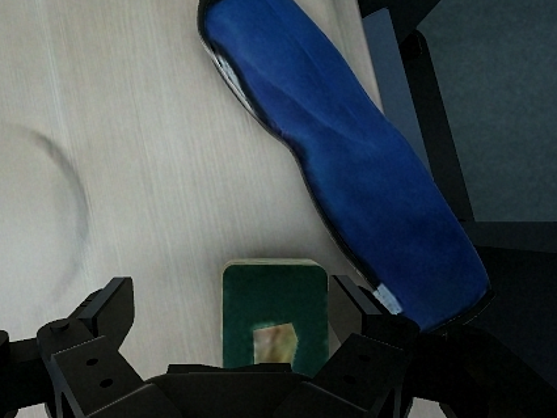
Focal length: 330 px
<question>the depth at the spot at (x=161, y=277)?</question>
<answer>23.4 centimeters</answer>
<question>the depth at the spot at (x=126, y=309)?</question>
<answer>12.7 centimeters</answer>
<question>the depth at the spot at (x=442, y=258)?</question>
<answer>23.8 centimeters</answer>
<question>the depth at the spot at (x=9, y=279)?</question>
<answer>21.9 centimeters</answer>
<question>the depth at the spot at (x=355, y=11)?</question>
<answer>26.2 centimeters</answer>
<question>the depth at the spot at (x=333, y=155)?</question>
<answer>24.0 centimeters</answer>
